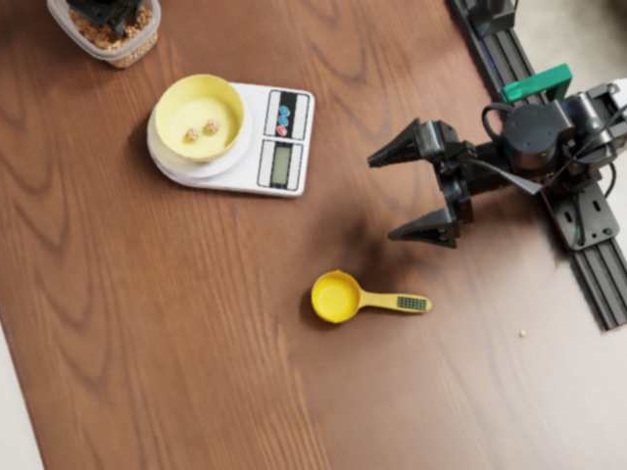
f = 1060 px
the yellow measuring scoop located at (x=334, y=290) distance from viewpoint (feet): 4.6
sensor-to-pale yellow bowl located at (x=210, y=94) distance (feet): 4.7
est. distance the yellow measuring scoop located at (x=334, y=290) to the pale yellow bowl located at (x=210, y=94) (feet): 1.0
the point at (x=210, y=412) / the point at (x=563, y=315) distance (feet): 1.6
